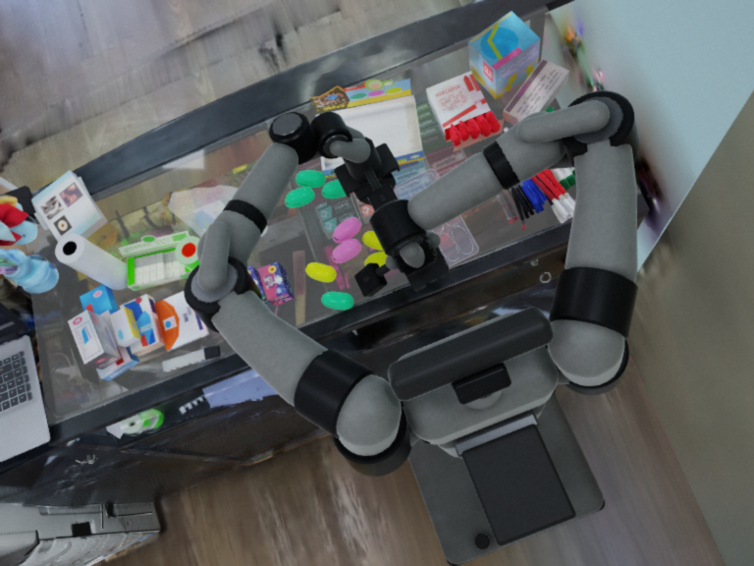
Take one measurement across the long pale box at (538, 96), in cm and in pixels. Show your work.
Real span: about 6.4 cm
Endpoints: (522, 84), (549, 105)
Span in the image = sqrt((549 - 522)^2 + (105 - 84)^2) = 34 px
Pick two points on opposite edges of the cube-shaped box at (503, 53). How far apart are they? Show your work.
Real span: about 12.5 cm
Endpoints: (486, 28), (523, 80)
Span in the image = sqrt((523 - 486)^2 + (80 - 28)^2) = 64 px
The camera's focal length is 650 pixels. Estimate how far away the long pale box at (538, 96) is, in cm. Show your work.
Distance from the camera = focal length * real span / span in the image = 650 * 6.4 / 34 = 122.4 cm
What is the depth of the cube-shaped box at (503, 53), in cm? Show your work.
Distance from the camera = focal length * real span / span in the image = 650 * 12.5 / 64 = 127.0 cm
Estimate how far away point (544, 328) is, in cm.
66.7
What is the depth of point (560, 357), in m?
0.713
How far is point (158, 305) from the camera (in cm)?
124.4
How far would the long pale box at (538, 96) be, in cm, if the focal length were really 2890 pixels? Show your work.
Distance from the camera = focal length * real span / span in the image = 2890 * 6.4 / 34 = 544.0 cm
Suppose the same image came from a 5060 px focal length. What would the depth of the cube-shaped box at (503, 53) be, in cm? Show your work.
Distance from the camera = focal length * real span / span in the image = 5060 * 12.5 / 64 = 988.3 cm
